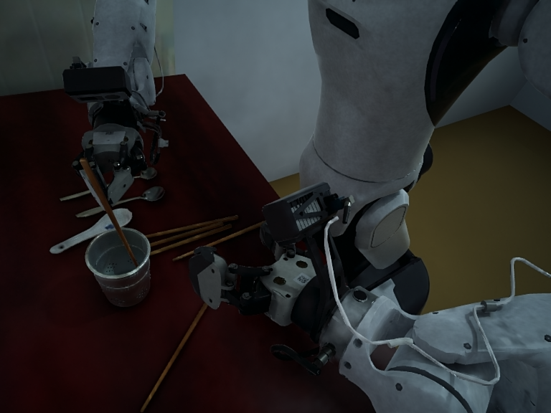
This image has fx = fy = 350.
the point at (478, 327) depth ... 269 millimeters.
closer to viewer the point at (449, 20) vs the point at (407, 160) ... The point at (449, 20).
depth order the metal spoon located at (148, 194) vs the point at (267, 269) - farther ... The metal spoon located at (148, 194).
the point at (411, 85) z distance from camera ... 470 millimeters.
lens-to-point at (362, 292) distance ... 323 millimeters.
